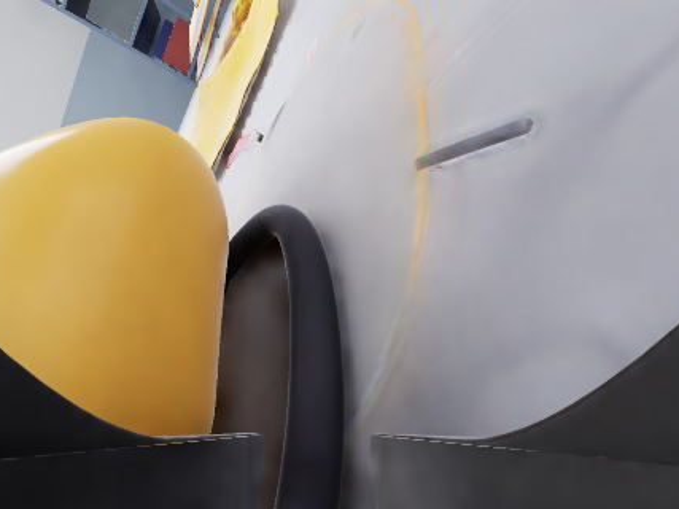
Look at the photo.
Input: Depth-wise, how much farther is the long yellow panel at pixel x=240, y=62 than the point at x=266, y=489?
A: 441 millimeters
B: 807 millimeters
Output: A
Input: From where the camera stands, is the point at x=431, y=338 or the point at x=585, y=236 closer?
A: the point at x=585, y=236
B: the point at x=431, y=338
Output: A
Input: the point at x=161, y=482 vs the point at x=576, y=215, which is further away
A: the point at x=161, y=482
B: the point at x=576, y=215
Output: B
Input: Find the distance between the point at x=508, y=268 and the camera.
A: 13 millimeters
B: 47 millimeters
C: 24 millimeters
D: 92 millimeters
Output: D
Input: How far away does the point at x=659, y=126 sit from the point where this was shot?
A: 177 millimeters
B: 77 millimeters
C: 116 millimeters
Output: B
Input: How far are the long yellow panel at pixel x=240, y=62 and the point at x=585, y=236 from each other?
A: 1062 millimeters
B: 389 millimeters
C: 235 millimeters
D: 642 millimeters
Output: D
